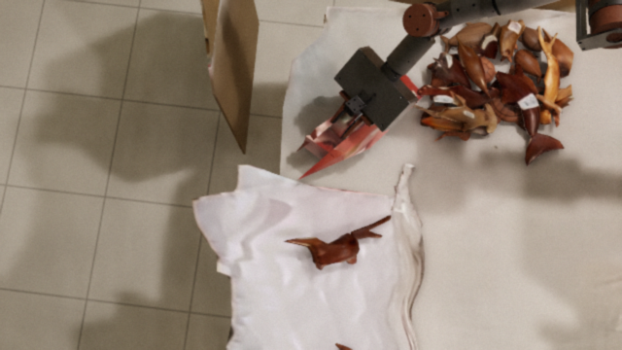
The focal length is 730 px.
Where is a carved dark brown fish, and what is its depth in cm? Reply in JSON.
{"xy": [445, 72], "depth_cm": 153.4}
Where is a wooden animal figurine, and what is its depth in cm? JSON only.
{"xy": [511, 115], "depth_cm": 153.7}
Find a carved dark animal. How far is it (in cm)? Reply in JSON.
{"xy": [489, 47], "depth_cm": 155.4}
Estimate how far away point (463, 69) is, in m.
1.545
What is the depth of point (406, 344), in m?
1.447
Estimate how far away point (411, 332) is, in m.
1.464
